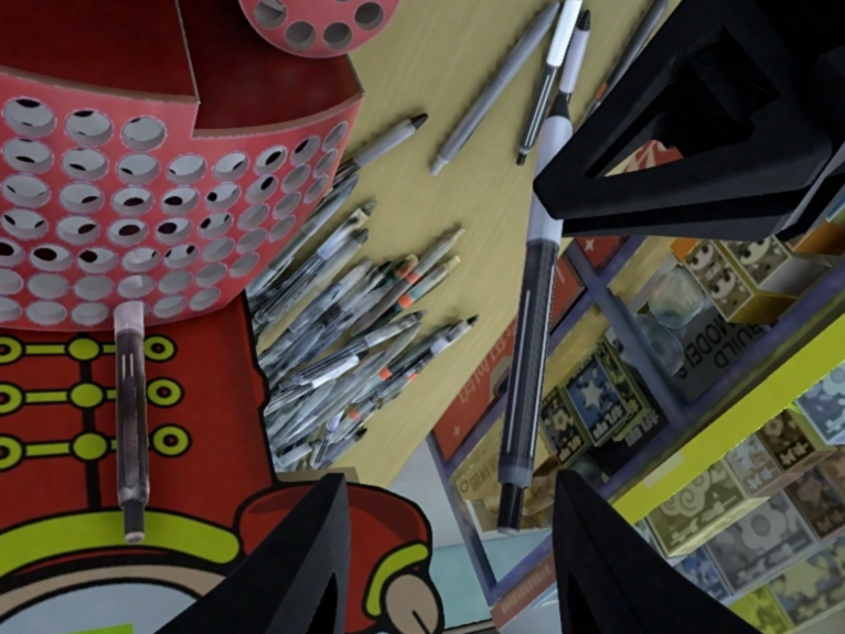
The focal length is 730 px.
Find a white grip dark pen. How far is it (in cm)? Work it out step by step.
Position in the image: (535, 321)
Edge pixels: (507, 534), (547, 212)
Span in pixels = sqrt((547 - 507)**2 + (534 - 212)**2) = 324 px
Physical span ~ 9.5 cm
Distance from the camera = focal length * physical span / span in pixels = 730 * 9.5 / 324 = 21.4 cm
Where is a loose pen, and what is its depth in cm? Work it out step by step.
Position in the image: (363, 285)
Edge pixels: (323, 324), (392, 261)
Span in pixels = sqrt((392 - 323)**2 + (324 - 261)**2) = 93 px
Physical span ~ 8.0 cm
Distance from the camera = focal length * physical span / span in pixels = 730 * 8.0 / 93 = 62.8 cm
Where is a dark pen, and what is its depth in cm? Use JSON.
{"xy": [130, 449], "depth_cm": 24.9}
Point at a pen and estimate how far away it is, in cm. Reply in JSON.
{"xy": [319, 283], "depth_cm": 55.6}
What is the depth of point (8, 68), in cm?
21.6
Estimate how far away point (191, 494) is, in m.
0.271
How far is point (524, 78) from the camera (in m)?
0.503
